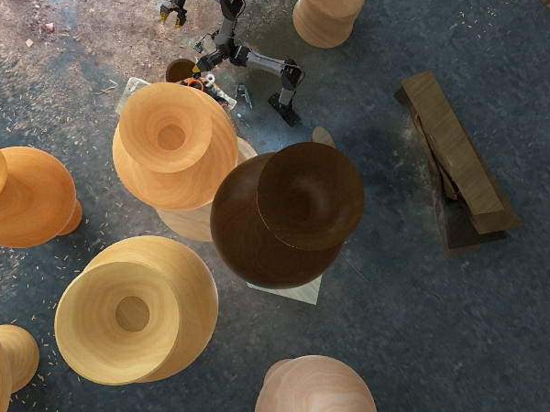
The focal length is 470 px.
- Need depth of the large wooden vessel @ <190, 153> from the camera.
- About 4.7 ft.
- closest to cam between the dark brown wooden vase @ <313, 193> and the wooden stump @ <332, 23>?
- The dark brown wooden vase, by the look of it.
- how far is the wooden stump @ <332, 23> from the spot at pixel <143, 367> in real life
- The distance is about 6.3 ft.
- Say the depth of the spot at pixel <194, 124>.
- Approximately 4.7 ft.
